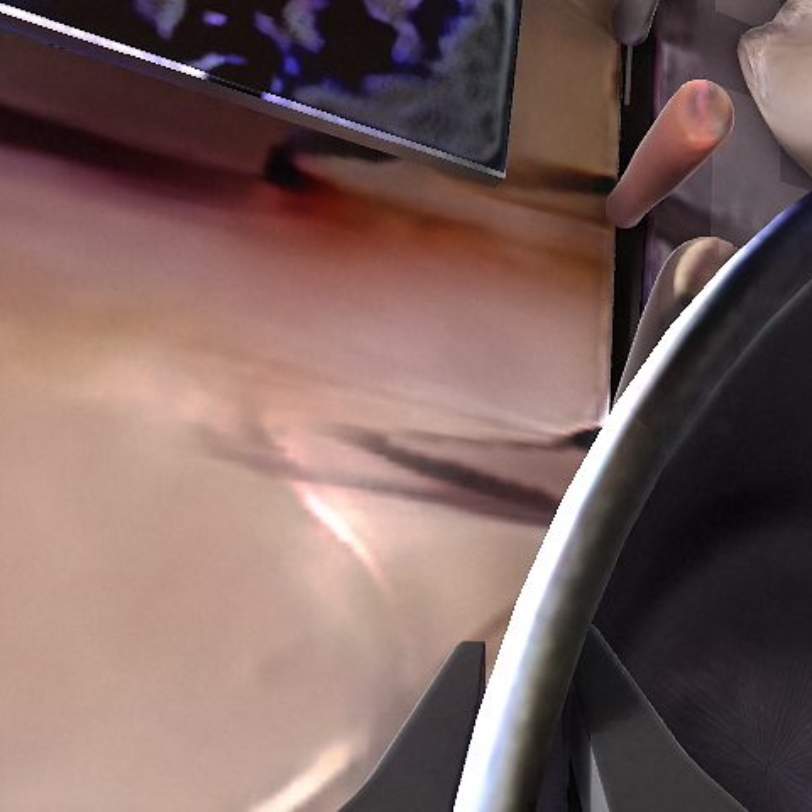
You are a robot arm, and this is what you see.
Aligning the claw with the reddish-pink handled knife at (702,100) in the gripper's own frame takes 5 centimeters right and 3 centimeters up.
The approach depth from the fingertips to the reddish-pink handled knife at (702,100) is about 19 centimeters.
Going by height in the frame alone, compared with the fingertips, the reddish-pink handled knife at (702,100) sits higher.
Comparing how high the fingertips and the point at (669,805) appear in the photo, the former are higher.
